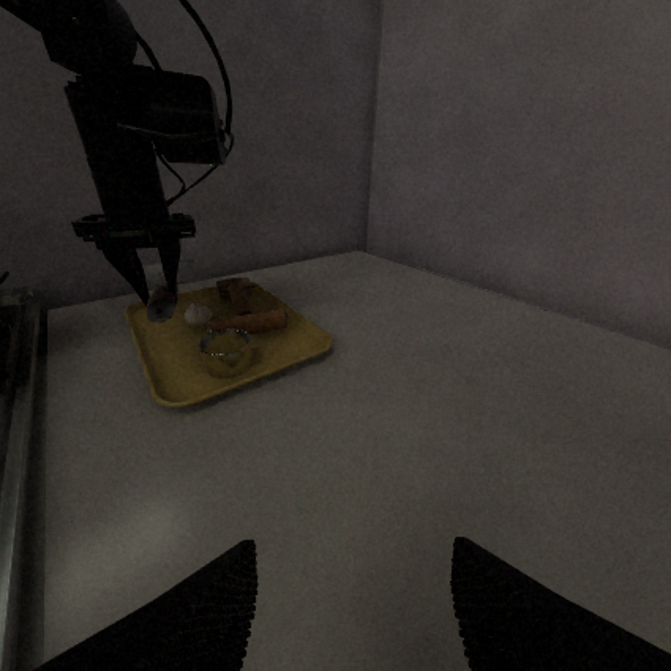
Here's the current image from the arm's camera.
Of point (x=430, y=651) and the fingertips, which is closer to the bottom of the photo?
Point (x=430, y=651)
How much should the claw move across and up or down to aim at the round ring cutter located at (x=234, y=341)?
Left 14.8 cm, up 3.9 cm
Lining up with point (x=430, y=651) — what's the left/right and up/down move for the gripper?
Right 4.4 cm, down 11.6 cm
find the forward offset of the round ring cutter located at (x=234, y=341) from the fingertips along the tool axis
31.0 cm
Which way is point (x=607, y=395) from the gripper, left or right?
Right
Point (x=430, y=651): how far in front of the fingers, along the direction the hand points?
7.8 cm
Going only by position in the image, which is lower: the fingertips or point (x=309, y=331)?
The fingertips
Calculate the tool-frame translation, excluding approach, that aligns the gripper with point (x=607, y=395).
Right 30.6 cm, down 2.2 cm
